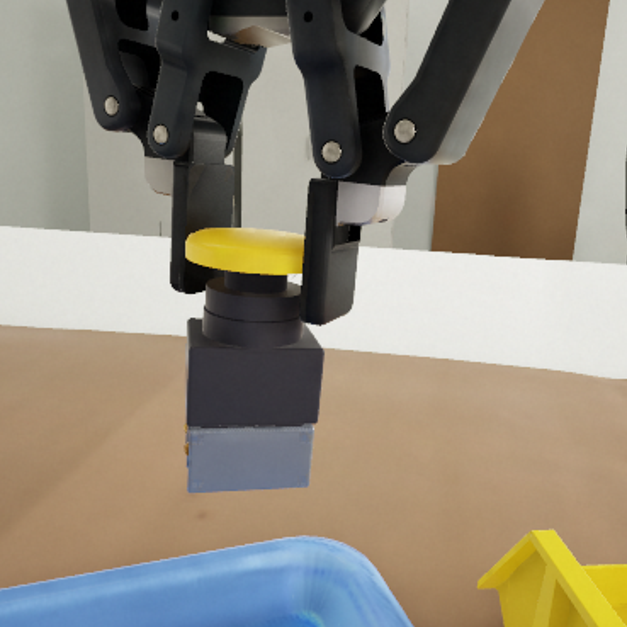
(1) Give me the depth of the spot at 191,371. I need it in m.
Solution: The picture puts the spot at 191,371 at a depth of 0.166 m.
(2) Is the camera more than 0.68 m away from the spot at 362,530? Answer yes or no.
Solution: No
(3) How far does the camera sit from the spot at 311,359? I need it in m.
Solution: From where the picture was taken, the spot at 311,359 is about 0.172 m away.
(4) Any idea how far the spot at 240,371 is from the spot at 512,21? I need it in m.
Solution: The spot at 240,371 and the spot at 512,21 sit about 0.107 m from each other.
